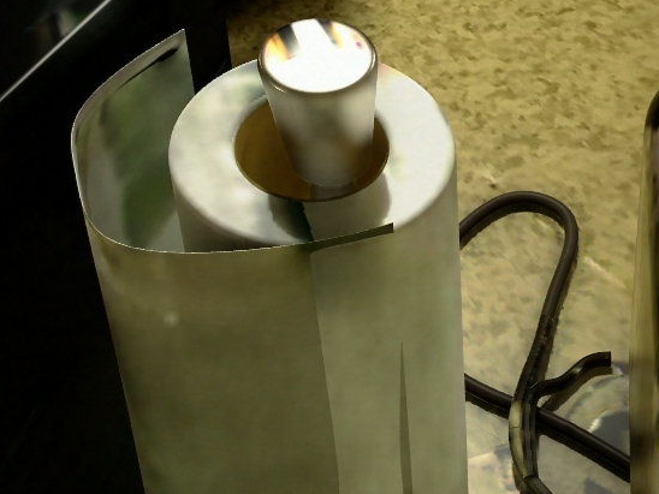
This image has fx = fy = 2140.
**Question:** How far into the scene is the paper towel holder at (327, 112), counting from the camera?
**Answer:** 23.2 in

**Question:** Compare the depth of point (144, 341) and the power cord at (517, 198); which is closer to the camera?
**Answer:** Point (144, 341)

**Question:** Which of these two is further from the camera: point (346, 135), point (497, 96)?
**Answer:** Point (497, 96)

